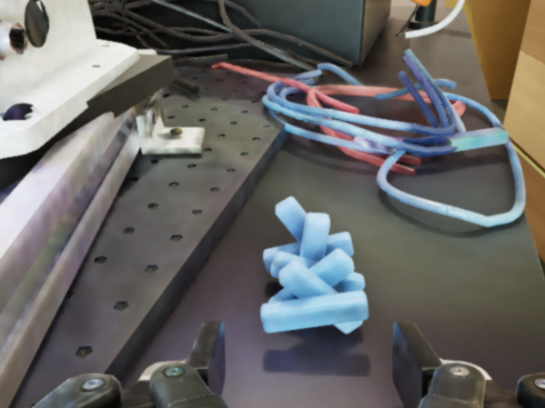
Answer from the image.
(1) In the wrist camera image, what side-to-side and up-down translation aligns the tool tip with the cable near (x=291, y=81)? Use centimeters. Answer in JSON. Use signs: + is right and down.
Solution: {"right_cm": -0.2, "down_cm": -11.4}
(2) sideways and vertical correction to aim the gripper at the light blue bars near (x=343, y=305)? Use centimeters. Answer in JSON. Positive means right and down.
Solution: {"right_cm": 1.4, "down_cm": -1.0}
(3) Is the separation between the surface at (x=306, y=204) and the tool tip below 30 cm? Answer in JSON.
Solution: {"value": true}
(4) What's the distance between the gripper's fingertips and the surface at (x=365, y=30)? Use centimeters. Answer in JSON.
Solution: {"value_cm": 44.9}
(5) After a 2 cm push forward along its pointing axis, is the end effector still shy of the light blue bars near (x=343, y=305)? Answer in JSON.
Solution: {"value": false}
